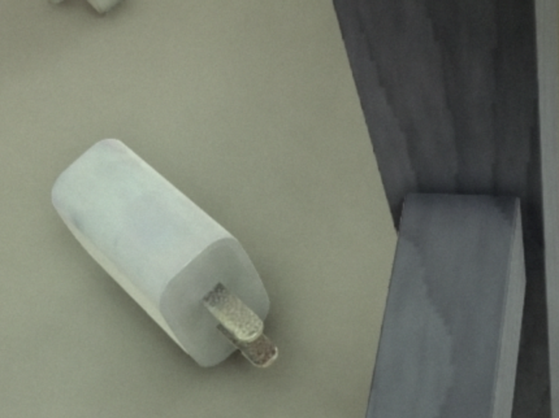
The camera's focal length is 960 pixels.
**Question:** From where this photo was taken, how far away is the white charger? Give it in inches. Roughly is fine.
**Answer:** 9

